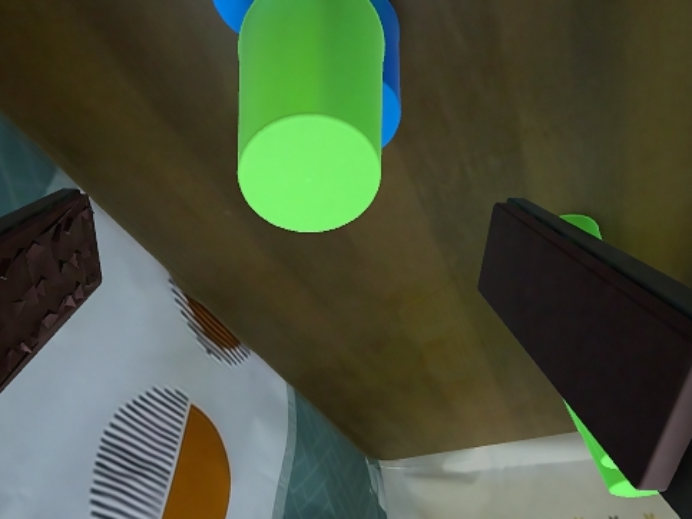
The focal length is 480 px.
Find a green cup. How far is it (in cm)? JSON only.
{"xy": [323, 185], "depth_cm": 14.3}
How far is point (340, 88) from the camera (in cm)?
13.5
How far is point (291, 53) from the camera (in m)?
0.144
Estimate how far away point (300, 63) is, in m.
0.139
